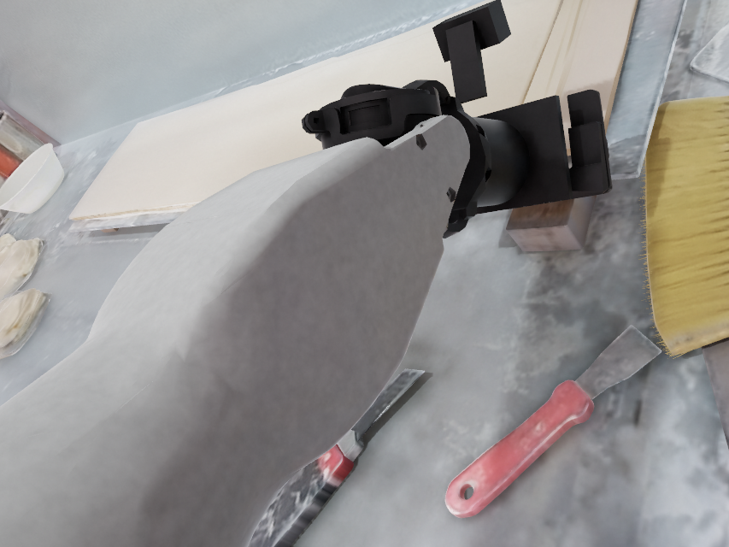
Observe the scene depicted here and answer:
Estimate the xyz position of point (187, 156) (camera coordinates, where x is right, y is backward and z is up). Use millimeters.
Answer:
(-271, -978, 179)

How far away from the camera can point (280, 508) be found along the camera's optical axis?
50.0cm

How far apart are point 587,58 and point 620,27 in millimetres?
38

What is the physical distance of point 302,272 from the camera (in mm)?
230

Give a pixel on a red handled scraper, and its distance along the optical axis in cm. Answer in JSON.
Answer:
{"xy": [536, 435], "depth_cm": 41.7}

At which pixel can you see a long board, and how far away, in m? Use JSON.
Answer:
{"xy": [634, 95], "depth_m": 0.497}

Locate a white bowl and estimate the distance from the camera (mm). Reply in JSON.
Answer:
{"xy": [41, 185], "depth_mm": 1462}

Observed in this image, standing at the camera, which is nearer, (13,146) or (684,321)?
(684,321)

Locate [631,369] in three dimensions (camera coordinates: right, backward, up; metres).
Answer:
(0.171, -0.405, -0.062)

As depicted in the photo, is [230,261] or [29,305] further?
[29,305]

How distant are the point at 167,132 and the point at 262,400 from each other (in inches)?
38.61

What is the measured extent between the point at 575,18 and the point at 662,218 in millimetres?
248

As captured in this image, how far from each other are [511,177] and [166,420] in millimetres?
272

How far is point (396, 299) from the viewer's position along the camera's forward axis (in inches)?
10.41

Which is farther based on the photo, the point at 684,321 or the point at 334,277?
the point at 684,321

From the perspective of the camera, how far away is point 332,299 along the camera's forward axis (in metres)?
0.24

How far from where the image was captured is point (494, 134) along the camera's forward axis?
0.38 metres

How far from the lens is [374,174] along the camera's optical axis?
261 millimetres

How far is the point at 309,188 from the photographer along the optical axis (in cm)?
23.7

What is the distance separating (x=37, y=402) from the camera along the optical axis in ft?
0.64

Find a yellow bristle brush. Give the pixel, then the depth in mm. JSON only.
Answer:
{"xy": [707, 238], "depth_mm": 406}
